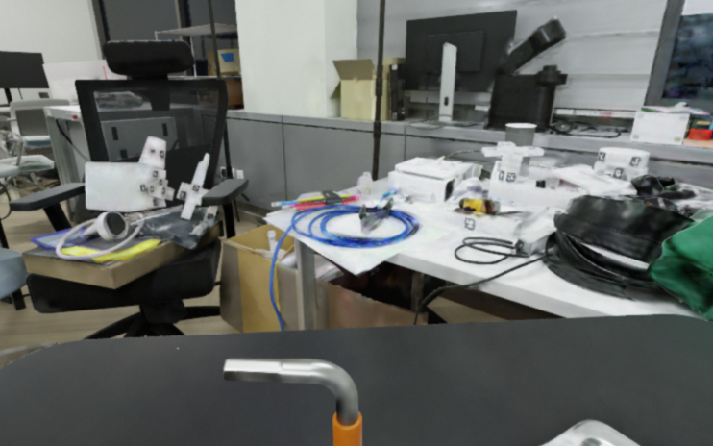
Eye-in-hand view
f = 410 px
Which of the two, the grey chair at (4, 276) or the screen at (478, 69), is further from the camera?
The screen
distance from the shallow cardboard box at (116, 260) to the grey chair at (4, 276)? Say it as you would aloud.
Thirty-six centimetres
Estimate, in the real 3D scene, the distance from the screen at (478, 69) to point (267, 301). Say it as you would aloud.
One hundred forty centimetres
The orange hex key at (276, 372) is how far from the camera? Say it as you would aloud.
Ten centimetres
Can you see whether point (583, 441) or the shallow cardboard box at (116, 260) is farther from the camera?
The shallow cardboard box at (116, 260)
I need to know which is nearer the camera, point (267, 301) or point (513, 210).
Point (513, 210)
